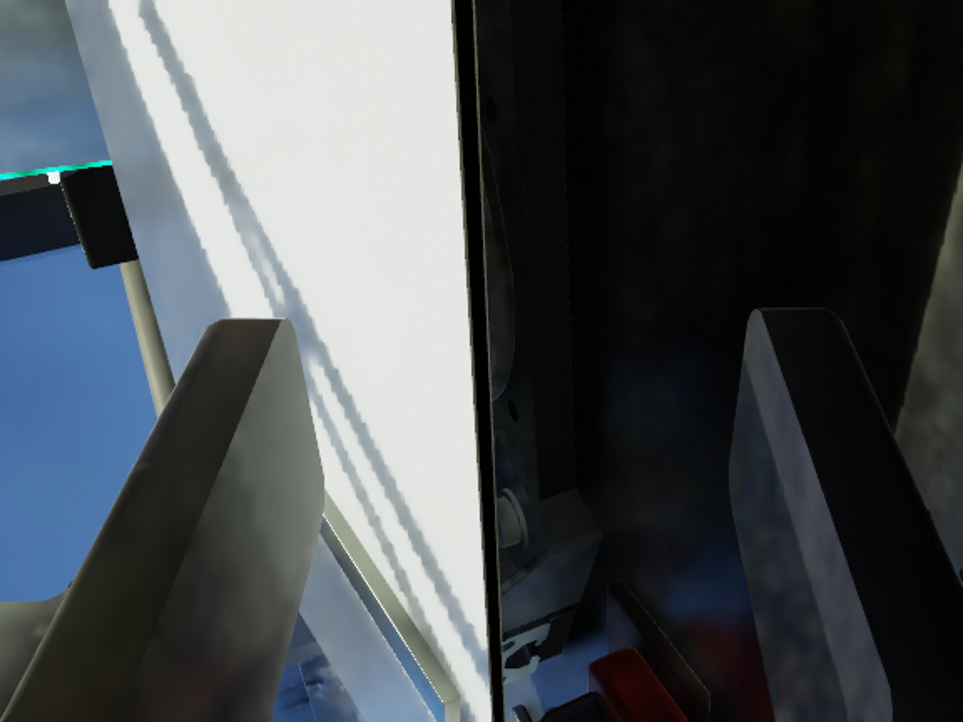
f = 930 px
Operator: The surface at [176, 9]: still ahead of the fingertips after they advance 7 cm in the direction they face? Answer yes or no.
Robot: yes
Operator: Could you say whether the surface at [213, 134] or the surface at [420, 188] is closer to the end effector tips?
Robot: the surface at [420, 188]
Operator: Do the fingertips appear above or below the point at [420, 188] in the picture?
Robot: below
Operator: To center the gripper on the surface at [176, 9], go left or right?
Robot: left
